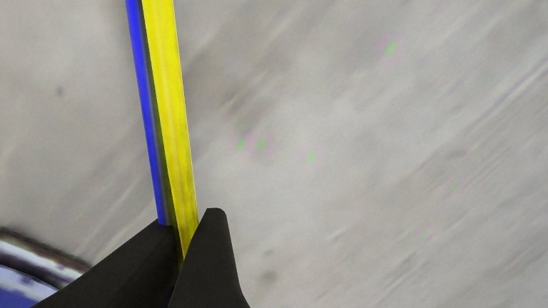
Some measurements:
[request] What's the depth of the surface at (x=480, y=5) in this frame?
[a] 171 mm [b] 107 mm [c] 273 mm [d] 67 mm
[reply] b
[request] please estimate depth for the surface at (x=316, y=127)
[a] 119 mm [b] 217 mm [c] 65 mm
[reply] a
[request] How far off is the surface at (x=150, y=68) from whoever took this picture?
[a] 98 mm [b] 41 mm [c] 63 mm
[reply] c
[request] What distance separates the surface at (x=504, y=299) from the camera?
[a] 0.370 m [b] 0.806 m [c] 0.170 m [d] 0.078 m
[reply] c
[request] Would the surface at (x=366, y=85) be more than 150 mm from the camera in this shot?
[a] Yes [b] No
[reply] b
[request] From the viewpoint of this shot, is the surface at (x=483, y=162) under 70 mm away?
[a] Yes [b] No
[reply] b
